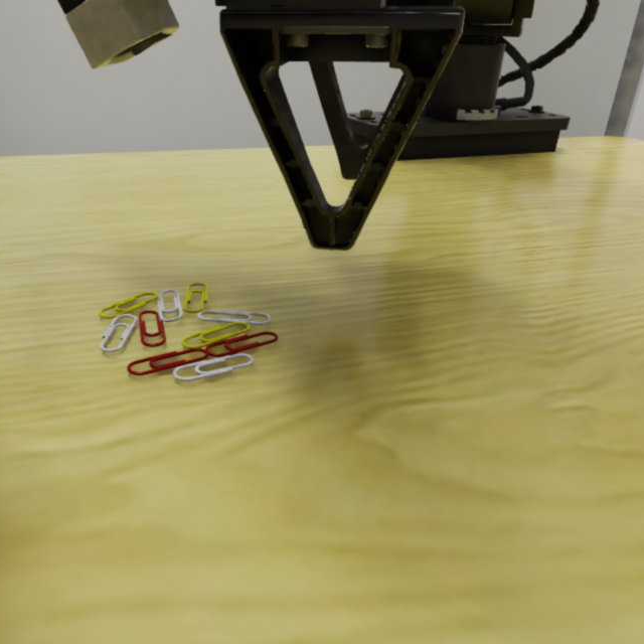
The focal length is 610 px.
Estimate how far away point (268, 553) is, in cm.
13.6
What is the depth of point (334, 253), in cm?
30.8
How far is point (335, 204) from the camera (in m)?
0.386
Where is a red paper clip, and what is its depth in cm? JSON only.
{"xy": [130, 365], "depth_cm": 20.2}
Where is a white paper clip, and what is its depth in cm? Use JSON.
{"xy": [196, 364], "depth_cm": 20.4}
